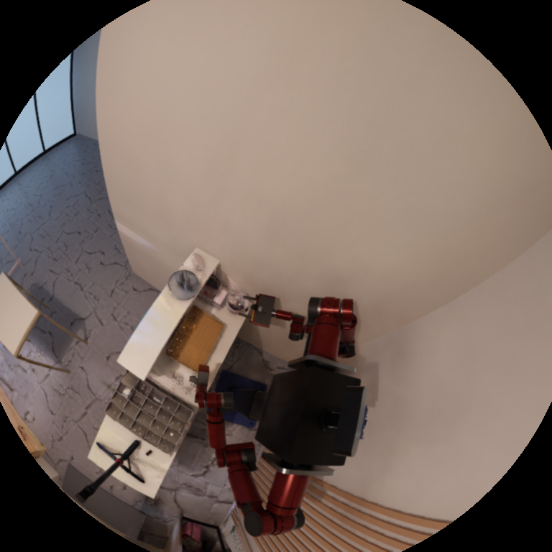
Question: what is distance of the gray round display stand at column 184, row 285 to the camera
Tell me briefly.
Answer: Roughly 875 millimetres from the viewpoint.

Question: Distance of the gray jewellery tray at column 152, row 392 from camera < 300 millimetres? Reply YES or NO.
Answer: NO.

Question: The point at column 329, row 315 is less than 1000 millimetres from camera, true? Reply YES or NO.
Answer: YES.

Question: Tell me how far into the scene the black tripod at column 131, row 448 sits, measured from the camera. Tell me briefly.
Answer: Approximately 538 millimetres.

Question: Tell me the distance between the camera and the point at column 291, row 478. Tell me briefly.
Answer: About 394 millimetres from the camera.

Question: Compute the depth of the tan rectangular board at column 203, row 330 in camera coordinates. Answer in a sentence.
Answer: That's 985 millimetres.

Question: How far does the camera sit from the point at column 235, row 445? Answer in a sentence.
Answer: The point at column 235, row 445 sits about 589 millimetres away.

